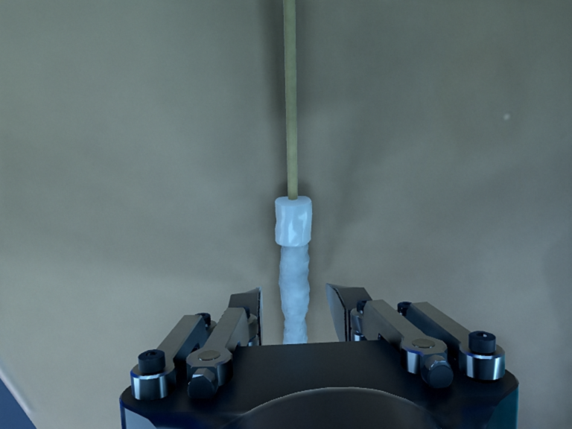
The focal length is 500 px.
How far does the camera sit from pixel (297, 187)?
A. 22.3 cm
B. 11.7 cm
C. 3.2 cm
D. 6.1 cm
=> A
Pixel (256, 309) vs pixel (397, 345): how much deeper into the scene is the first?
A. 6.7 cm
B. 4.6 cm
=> B
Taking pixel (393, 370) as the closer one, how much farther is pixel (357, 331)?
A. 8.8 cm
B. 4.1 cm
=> B
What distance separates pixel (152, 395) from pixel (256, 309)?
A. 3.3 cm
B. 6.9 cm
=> B
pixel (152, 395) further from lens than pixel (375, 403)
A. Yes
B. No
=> A
